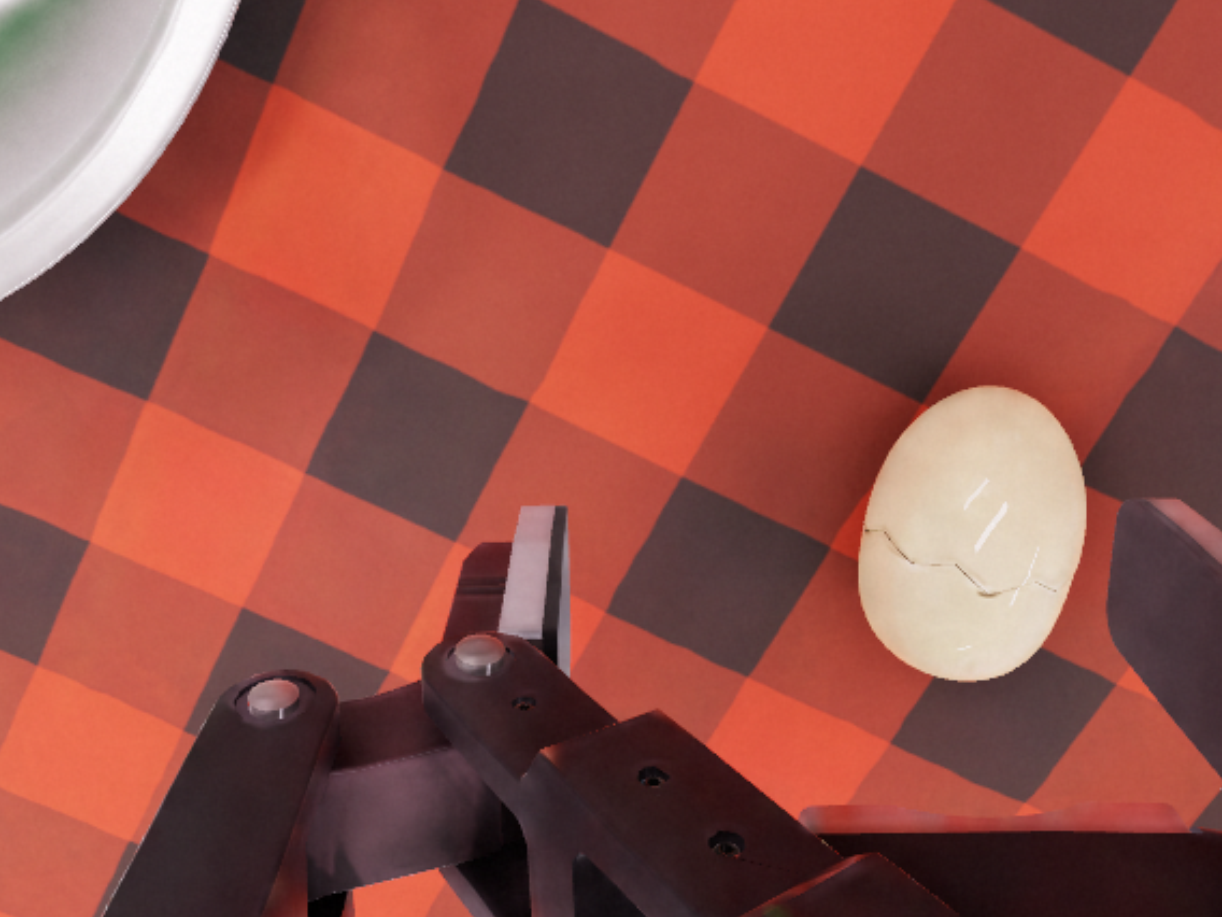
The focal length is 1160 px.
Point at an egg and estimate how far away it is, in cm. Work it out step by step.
Location: (939, 483)
Edge pixels: (893, 448), (1086, 525)
Apparent span = √((1086 − 893)² + (525 − 448)²) = 208 px
True span ≈ 4.1 cm
Depth = focal length × true span ÷ apparent span = 1160 × 4.1 ÷ 208 = 22.9 cm
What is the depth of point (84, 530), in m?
0.286
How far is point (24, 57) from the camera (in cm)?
24.3
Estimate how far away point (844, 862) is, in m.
0.080
